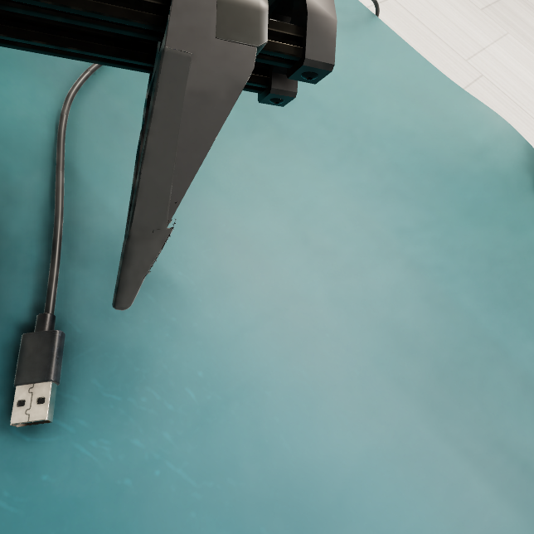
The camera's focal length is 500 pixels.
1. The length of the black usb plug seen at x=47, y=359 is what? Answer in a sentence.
The length of the black usb plug seen at x=47, y=359 is about 3.8 cm.
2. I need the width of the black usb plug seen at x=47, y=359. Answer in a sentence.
Edge to edge, the black usb plug seen at x=47, y=359 spans 1.4 cm.
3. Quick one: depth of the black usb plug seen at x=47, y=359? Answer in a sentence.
From where the picture was taken, the black usb plug seen at x=47, y=359 is about 16.9 cm away.
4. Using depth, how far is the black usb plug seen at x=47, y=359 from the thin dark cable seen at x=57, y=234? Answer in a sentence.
The distance from the black usb plug seen at x=47, y=359 to the thin dark cable seen at x=57, y=234 is 5.3 cm.
